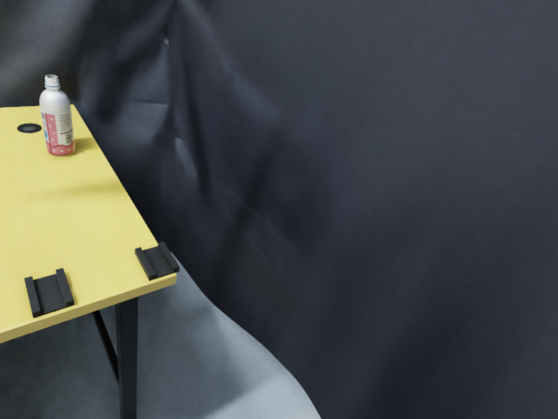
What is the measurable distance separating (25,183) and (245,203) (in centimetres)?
60.4

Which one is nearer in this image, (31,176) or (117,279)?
(117,279)

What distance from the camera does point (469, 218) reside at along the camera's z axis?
0.64 m

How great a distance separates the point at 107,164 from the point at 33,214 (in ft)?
0.80

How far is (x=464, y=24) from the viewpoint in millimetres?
583

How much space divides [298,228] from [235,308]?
0.55 m

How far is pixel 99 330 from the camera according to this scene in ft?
3.61

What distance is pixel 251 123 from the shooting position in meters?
1.02

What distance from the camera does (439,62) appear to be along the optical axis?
0.62 m

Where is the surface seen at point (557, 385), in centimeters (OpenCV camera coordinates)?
(41.1, 26.1, 57.4)

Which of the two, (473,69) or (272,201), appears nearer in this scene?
(473,69)

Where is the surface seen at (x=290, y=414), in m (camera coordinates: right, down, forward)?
(0.037, 0.709, 1.241)

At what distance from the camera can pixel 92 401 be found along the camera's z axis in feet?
3.58

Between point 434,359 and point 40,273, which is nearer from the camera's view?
point 40,273

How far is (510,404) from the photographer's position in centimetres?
63.3

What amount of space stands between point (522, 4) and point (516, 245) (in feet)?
1.12

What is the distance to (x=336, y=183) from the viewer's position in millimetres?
833

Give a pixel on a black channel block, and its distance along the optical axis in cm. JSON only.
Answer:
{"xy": [154, 257], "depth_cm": 66.6}
